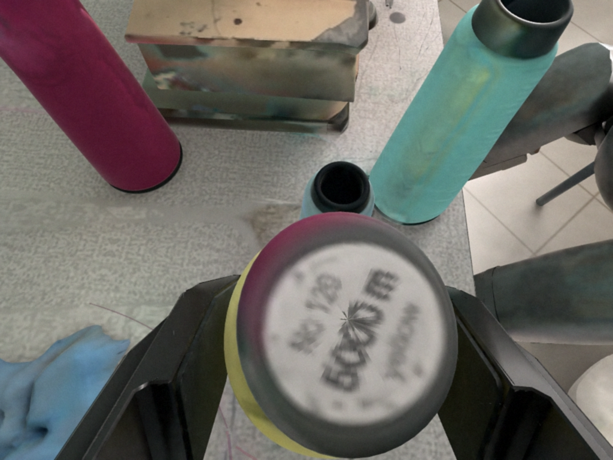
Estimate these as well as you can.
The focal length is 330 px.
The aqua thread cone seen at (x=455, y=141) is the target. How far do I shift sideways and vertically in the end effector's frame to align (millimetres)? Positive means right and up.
77, 32
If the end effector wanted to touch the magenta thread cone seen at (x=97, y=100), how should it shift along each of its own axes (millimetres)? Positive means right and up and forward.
-131, 52, 120
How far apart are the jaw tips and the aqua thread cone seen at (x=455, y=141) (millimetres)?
125
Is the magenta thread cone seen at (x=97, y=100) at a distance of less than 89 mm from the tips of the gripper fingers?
Nope
